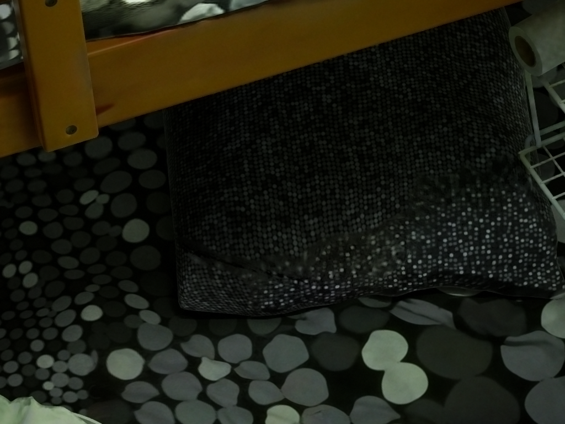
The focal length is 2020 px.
How far away does pixel (x=438, y=143) sit from the point where this was shot?
About 244cm from the camera.

Depth estimate for the white wire shelf rack at (x=527, y=150), please.
Close to 240cm.

Is pixel (x=37, y=39) farther from the camera than pixel (x=547, y=96)?
no

What's the depth to pixel (x=17, y=86)?
The camera is 171cm from pixel (x=17, y=86).

From this vantage point, how far off is pixel (x=456, y=81)?
Its depth is about 250cm.

Tell me if pixel (x=306, y=279) is nearer to the camera than 200cm.
no

Depth estimate for pixel (x=265, y=220), please.
Its depth is about 240cm.

How distant is pixel (x=456, y=81) from pixel (x=17, y=86)?
approx 91cm

